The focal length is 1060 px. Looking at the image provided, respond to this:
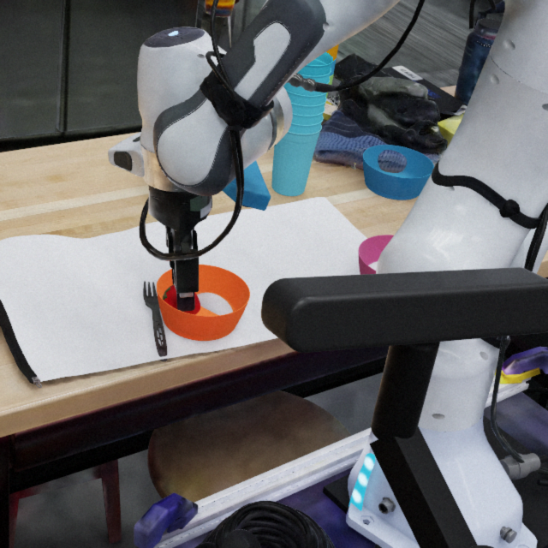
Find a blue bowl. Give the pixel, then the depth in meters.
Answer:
(417, 180), 1.717 meters

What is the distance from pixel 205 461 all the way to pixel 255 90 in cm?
77.5

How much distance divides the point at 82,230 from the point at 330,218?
1.241 feet

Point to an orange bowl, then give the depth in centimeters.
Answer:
(212, 282), 141.3 centimeters

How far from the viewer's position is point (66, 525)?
2.401 m

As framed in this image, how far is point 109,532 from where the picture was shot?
7.728ft

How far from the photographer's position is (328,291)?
52.8 cm

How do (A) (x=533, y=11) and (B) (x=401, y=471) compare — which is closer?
(B) (x=401, y=471)

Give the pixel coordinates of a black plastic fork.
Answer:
[151, 304]

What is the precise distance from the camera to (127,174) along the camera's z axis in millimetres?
1697

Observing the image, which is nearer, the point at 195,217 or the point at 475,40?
the point at 195,217

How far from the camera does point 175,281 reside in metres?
1.299

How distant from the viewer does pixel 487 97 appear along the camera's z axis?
93.4cm

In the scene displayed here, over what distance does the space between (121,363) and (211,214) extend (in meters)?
0.406

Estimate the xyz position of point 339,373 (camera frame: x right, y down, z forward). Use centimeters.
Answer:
(15.0, 22.9, 244.3)

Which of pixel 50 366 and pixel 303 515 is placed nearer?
pixel 303 515

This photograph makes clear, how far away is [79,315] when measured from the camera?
135.5 centimetres

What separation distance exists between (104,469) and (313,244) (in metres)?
0.924

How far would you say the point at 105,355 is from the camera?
4.244ft

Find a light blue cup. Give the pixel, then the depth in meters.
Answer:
(321, 98), 1.616 meters

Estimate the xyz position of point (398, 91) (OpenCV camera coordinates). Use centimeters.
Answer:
(22.2, -32.6, 189.9)
